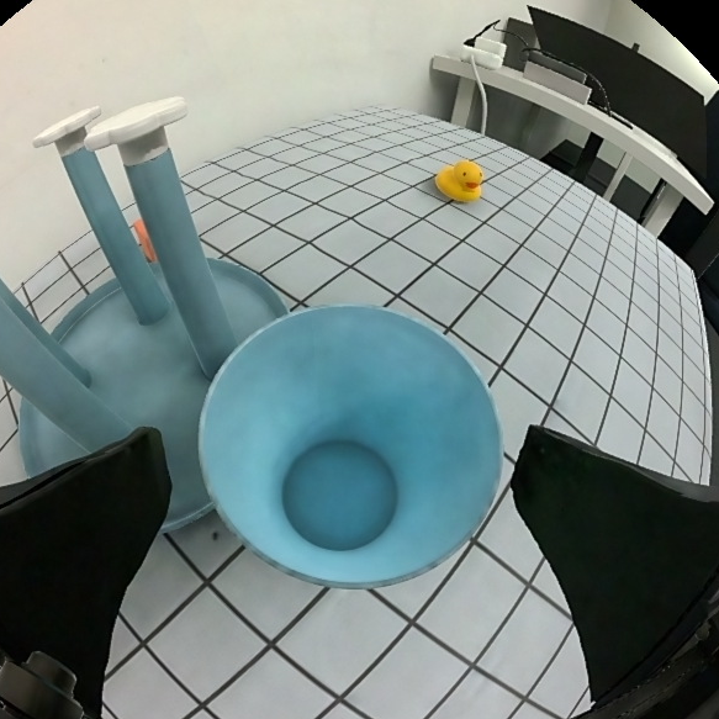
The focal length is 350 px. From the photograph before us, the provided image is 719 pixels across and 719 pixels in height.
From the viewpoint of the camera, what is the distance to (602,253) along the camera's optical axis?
30.6 cm

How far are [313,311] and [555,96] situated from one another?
708 millimetres

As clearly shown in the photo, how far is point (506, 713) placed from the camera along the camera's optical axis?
9.0 cm

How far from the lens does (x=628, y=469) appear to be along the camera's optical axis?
0.052 m

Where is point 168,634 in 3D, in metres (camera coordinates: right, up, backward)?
(-0.083, -0.118, -0.100)

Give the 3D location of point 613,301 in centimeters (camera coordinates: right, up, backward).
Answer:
(23.4, 6.1, -25.9)

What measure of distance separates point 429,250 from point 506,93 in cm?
123.0

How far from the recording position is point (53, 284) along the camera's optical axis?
212 millimetres

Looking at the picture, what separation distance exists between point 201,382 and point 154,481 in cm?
10.4

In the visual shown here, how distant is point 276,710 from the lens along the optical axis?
0.087 metres

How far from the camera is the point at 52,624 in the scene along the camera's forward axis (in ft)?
0.089

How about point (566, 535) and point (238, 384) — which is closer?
point (566, 535)

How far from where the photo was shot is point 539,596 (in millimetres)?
125

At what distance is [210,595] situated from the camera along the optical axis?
0.374 feet

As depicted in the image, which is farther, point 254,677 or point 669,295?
point 669,295

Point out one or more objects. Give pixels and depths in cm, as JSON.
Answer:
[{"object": "white power strip", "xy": [482, 57], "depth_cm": 46.8}, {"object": "light grey box", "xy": [535, 72], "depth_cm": 51.2}, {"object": "blue cup stand", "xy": [141, 336], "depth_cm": 18.3}, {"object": "yellow toy", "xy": [455, 179], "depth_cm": 28.9}]

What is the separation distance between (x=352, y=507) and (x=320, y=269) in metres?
0.155

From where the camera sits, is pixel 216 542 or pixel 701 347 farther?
pixel 701 347
